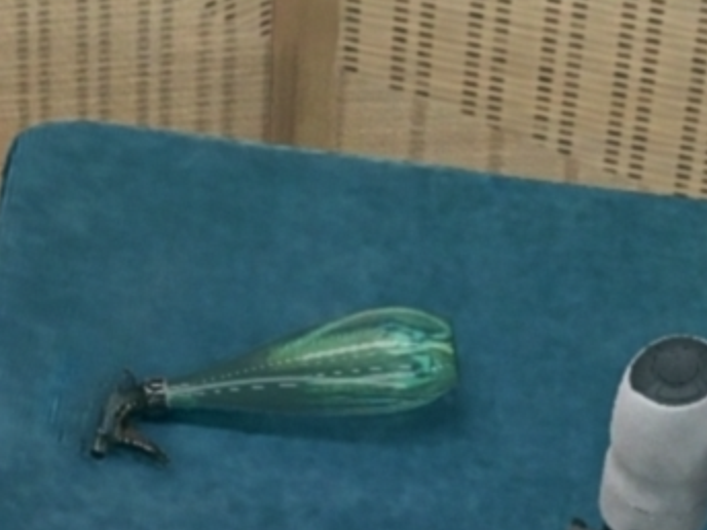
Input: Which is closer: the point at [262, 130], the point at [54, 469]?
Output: point at [54, 469]
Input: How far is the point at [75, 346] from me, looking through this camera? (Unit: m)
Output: 4.45
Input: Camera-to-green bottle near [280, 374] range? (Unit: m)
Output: 4.37
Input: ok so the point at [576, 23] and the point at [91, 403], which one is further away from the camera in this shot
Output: point at [576, 23]
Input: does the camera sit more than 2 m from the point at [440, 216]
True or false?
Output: True.
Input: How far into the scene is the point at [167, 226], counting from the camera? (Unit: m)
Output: 4.54
